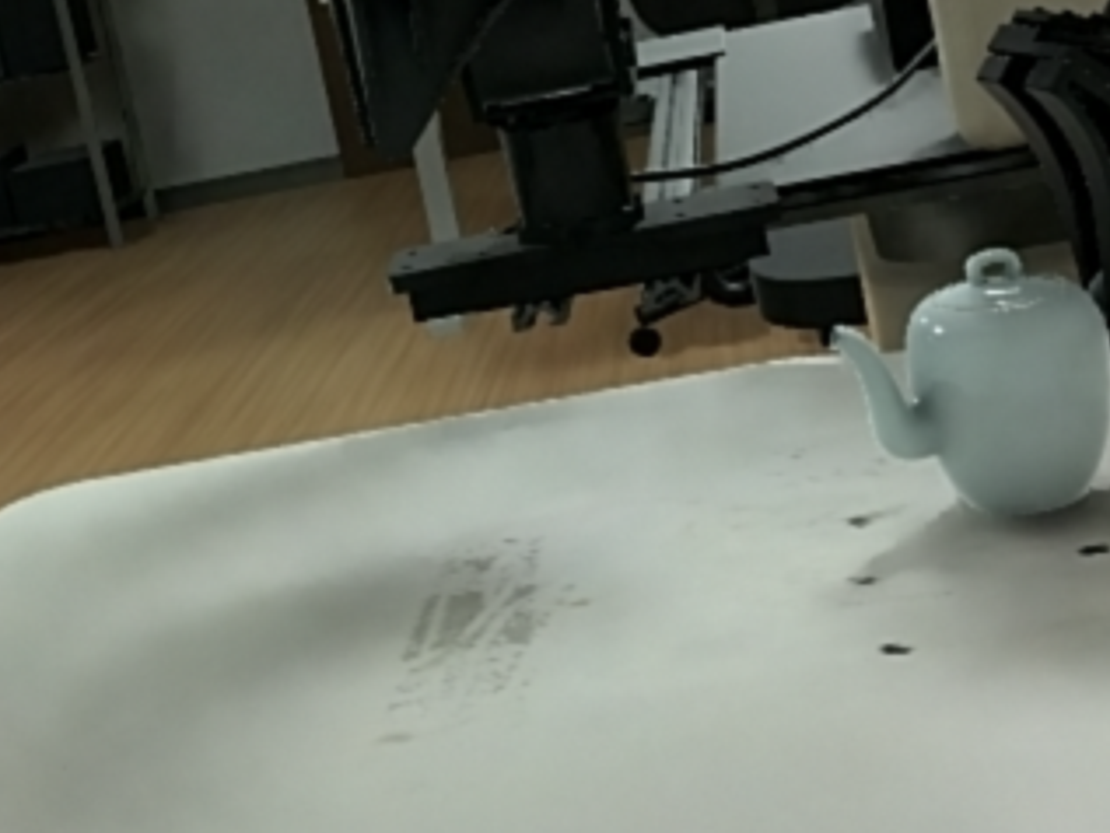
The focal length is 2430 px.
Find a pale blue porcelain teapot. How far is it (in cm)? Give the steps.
Location: (1013, 442)
Edges: (993, 308), (1063, 507)
Span in pixels = √((1063 − 993)² + (507 − 308)²) = 211 px
True span ≈ 7.6 cm
Depth = focal length × true span ÷ span in pixels = 2430 × 7.6 ÷ 211 = 87.5 cm
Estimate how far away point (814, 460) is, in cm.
97.1
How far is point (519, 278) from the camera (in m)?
1.210
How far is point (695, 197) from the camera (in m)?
1.252
